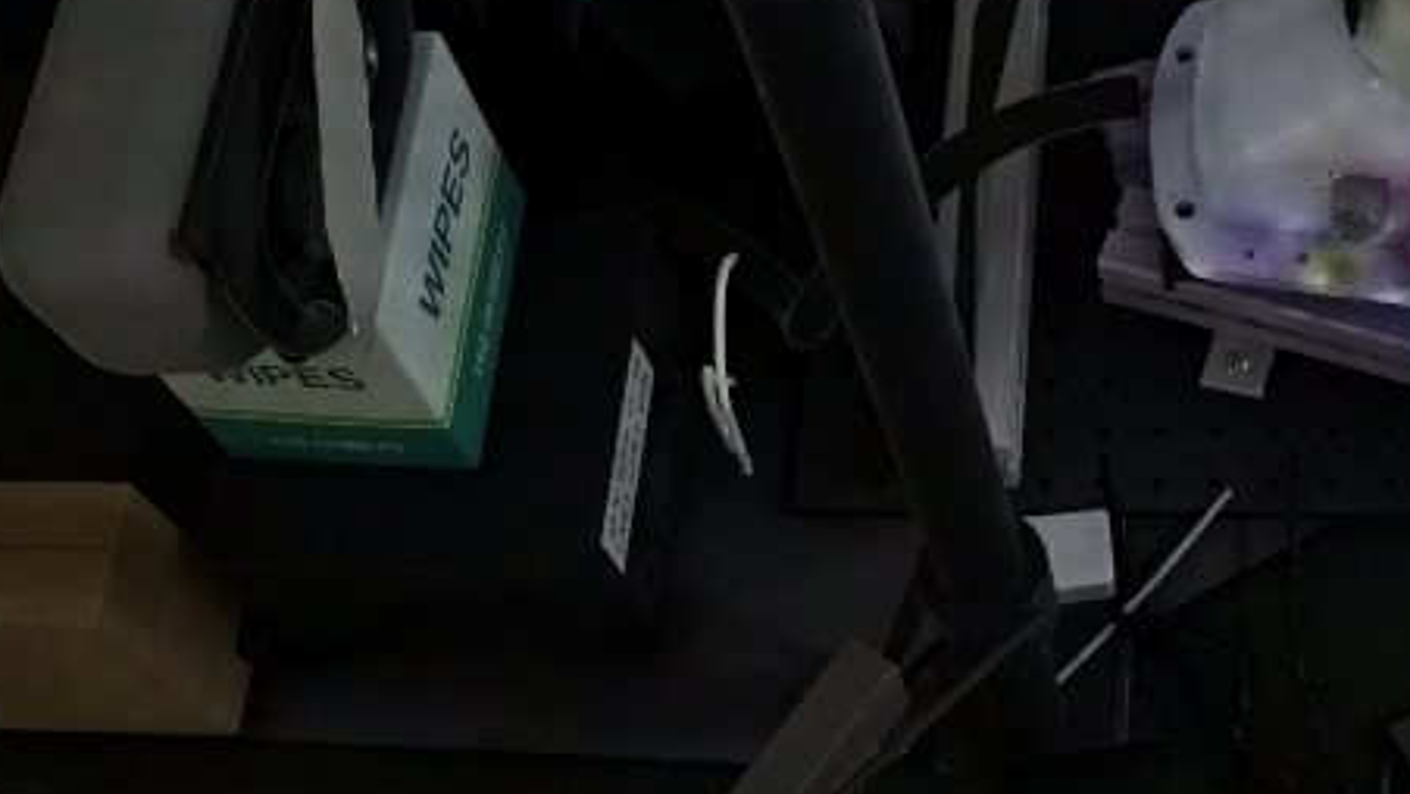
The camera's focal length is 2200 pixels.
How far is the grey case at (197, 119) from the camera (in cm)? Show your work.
True size ≈ 12.8 cm
Endpoints: (32, 97), (396, 146)
Size in pixels = √((396 − 32)² + (146 − 97)²) = 367 px
Distance = focal length × true size / size in pixels = 2200 × 12.8 / 367 = 76.7 cm
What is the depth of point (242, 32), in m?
0.75
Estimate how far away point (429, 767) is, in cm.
96.5
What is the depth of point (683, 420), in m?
1.00
